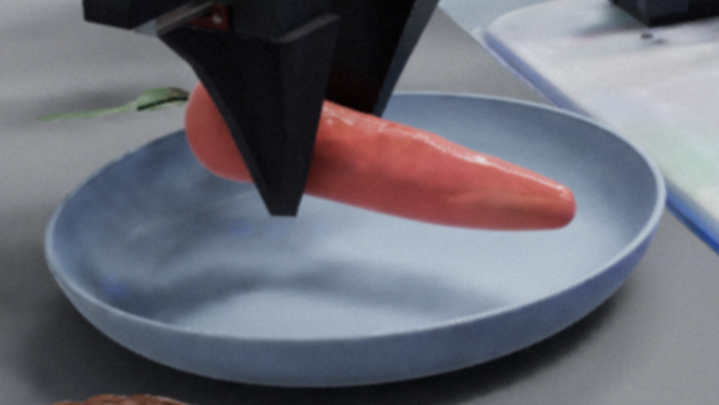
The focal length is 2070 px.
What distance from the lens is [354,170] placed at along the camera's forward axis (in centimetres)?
63.8

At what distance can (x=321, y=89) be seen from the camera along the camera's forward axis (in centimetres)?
62.0

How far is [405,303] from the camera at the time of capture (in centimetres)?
64.2

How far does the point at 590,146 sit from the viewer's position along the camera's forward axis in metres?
0.705

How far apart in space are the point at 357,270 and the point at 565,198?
3.41 inches

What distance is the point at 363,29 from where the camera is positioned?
65.8 centimetres

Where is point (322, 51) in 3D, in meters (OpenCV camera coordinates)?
(-0.011, -0.044, 0.607)

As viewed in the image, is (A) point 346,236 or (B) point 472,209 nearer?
(B) point 472,209

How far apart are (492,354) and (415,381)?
0.090 feet

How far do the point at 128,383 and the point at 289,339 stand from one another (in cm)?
7.1

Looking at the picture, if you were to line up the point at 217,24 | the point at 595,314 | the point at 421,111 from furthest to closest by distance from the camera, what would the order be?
1. the point at 421,111
2. the point at 595,314
3. the point at 217,24

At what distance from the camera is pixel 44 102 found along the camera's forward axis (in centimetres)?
86.1

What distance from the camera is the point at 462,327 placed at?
574mm

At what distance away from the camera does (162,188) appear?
28.45 inches

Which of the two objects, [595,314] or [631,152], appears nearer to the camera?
[595,314]

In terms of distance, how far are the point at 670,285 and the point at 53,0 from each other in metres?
0.443

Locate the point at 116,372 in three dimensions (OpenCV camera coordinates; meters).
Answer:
(-0.074, 0.052, 0.627)

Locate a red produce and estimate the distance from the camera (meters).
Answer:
(403, 159), 0.631 meters
